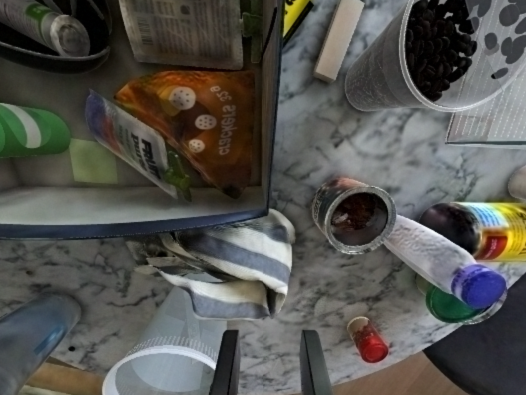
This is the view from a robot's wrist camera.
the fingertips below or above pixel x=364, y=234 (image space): below
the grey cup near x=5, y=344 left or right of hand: left
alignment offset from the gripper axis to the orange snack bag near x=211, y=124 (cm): left: 5.2, then up: 9.8
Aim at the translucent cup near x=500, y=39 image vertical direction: up
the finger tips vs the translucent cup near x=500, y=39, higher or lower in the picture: lower
